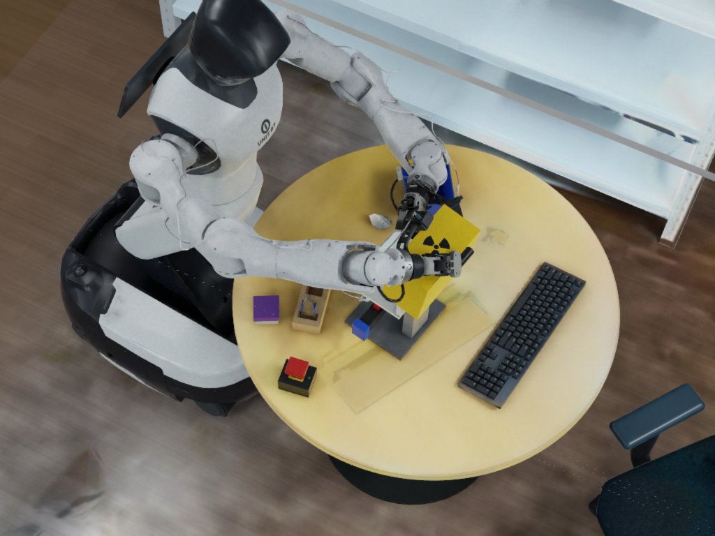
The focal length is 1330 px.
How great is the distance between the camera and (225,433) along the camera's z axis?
4.067 m

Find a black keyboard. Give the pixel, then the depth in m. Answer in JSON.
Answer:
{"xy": [521, 339], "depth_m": 3.384}

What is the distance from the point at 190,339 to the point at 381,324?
27.30 inches

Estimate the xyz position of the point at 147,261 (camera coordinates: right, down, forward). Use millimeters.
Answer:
(-614, -19, 3899)

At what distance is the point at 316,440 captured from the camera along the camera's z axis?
3.250 metres

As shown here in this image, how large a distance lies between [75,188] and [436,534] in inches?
67.15

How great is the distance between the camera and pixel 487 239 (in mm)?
3574

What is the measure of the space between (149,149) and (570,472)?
68.56 inches

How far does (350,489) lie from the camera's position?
156.70 inches

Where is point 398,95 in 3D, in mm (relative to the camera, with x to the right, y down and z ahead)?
(139, -589, 4540)

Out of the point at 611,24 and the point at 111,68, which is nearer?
the point at 611,24

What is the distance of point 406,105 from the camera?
178.65 inches

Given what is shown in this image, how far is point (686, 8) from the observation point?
11.964 feet

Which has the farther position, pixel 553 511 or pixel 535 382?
pixel 553 511

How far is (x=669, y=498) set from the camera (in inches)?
137.51

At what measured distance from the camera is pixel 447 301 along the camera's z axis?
136.57 inches

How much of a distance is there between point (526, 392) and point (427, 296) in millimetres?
459

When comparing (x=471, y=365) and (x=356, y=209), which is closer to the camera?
(x=471, y=365)
